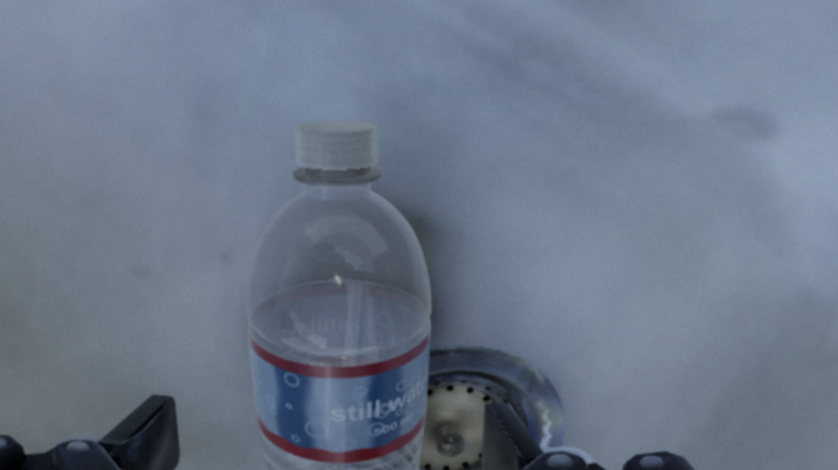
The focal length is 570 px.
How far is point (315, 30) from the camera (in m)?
0.215
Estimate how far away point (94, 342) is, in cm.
24.0
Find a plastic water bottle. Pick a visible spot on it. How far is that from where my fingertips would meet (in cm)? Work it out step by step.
Where the fingertips would meet: at (331, 419), depth ≈ 15.8 cm
Plastic water bottle: at (367, 299), depth ≈ 17.0 cm
Forward = object depth − fingertip depth = 17.0 − 15.8 = 1.2 cm
Right of the fingertips ≈ 1.1 cm
Down from the fingertips ≈ -3.5 cm
Total distance = √(forward² + right² + down²) = √(1.2² + 1.1² + (-3.5)²) = 3.9 cm
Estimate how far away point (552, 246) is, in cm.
23.3
